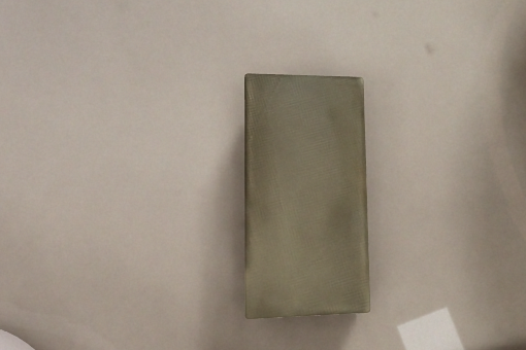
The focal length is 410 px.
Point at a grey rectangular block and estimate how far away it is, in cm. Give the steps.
Location: (296, 171)
Edge pixels: (307, 75), (307, 316)
Apparent size = 316 - 75 = 241 px
Physical size ≈ 10.5 cm
Distance = focal length × physical size / apparent size = 410 × 10.5 / 241 = 17.9 cm
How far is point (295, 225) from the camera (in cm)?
17.2
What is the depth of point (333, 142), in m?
0.179
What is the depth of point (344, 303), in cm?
16.7
